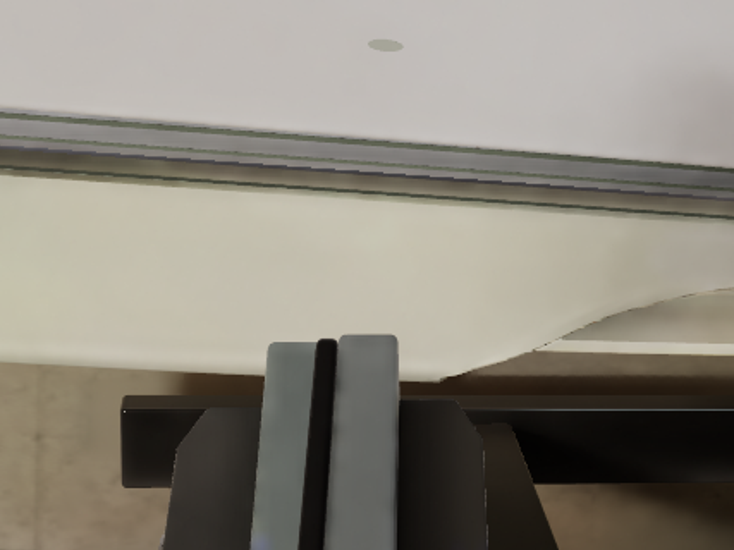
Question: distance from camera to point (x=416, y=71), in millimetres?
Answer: I'd say 223 millimetres.

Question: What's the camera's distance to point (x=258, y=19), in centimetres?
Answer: It's 22 centimetres away.

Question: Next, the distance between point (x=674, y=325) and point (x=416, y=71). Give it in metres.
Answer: That's roughly 0.10 metres.

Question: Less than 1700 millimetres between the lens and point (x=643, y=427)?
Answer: yes

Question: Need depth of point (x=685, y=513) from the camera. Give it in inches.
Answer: I'd estimate 50 inches.

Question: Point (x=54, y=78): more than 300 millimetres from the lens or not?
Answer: no

